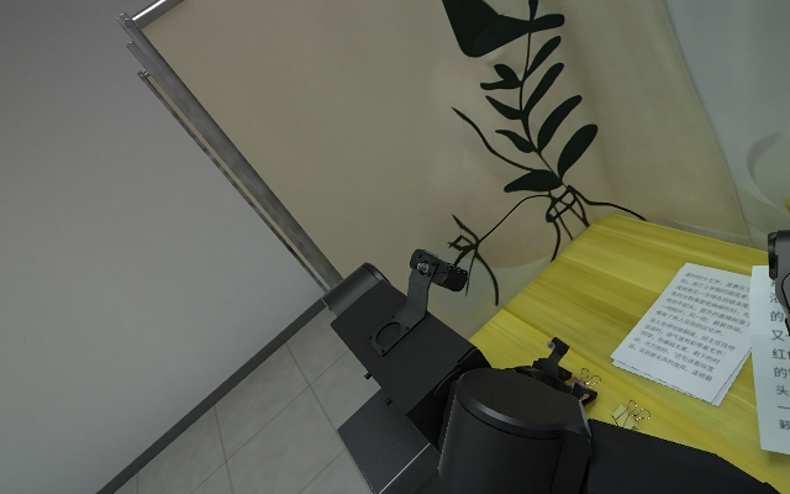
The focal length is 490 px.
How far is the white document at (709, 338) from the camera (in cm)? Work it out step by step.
Actual size ≈ 21.2 cm
Opposite edges: (657, 300), (741, 361)
Size in pixels = √((741 − 657)² + (361 − 300)²) = 104 px
Distance = focal length × actual size ÷ size in pixels = 490 × 21.2 ÷ 104 = 99.9 cm
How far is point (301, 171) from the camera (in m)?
1.003
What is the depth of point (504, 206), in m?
1.232
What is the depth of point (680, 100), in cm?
92.4
